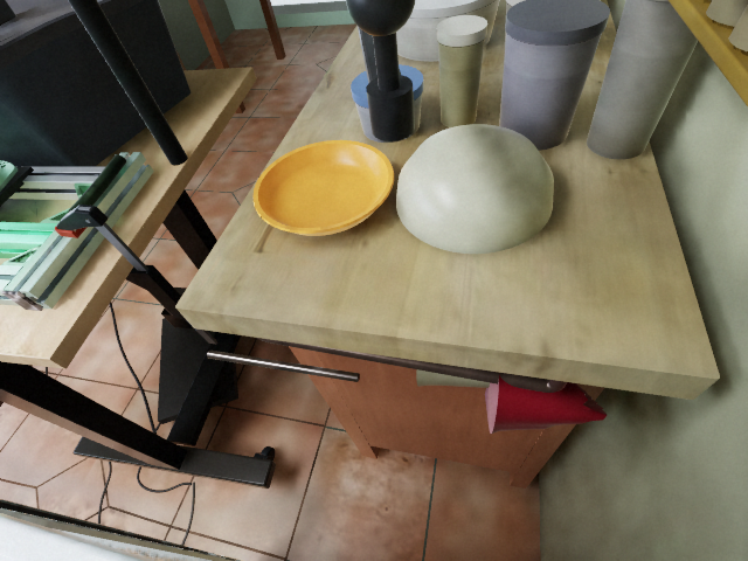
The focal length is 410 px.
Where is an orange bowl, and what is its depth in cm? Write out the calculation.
Pixel: (298, 185)
Opposite edges: (254, 188), (392, 188)
Size in the image = 392 - 254 = 138 px
True size ≈ 18.0 cm
Depth = focal length × true size / size in the image = 410 × 18.0 / 138 = 53.5 cm
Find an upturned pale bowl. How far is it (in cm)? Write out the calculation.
Pixel: (465, 178)
Opposite edges: (397, 188), (553, 188)
Size in the image = 553 - 397 = 156 px
True size ≈ 17.4 cm
Depth = focal length × true size / size in the image = 410 × 17.4 / 156 = 45.7 cm
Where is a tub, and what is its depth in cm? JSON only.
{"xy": [642, 52], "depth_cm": 42.2}
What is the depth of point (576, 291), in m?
0.40
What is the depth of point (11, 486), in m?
1.26
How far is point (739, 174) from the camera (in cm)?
37.2
